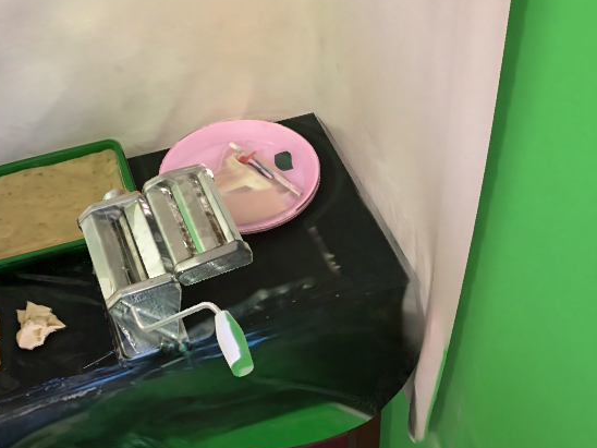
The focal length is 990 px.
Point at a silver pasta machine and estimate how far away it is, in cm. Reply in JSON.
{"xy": [182, 245], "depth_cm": 132.6}
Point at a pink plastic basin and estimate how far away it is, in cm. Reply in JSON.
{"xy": [256, 136], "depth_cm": 166.2}
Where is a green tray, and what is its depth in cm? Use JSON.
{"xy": [62, 184], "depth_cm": 160.3}
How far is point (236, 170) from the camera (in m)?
1.58
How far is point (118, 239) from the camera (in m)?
1.38
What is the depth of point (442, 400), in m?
1.48
